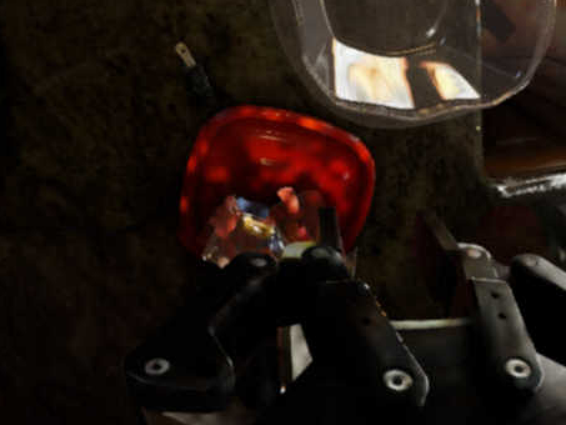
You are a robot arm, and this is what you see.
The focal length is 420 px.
Of the spot at (x=31, y=220) and the spot at (x=537, y=394), which lies nearer to the camera?
=> spot at (x=537, y=394)
Quick check: how far is the spot at (x=299, y=411) from the spot at (x=123, y=130) in cm?
=> 31.1
how much deeper in the frame is the spot at (x=305, y=313) than the spot at (x=299, y=411)
Report lengths in cm.
=> 5.3
How much distance separates the camera from the spot at (x=123, y=130) in cm?
=> 32.9
